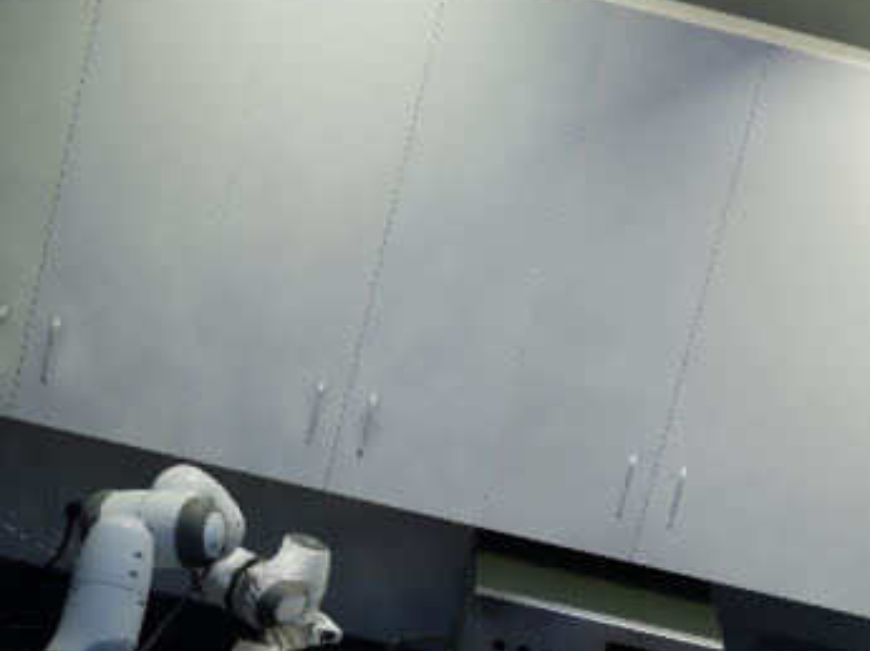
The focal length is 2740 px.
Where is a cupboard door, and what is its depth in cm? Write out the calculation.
Location: (371, 59)
Endpoints: (229, 186), (388, 224)
Apparent size = √((388 - 229)² + (224 - 186)²) = 163 px
Actual size ≈ 26.5 cm
Distance from the camera = focal length · actual size / apparent size = 2740 · 26.5 / 163 = 445.5 cm
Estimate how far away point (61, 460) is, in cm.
488.9
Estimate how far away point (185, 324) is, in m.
4.515
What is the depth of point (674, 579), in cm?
478.4
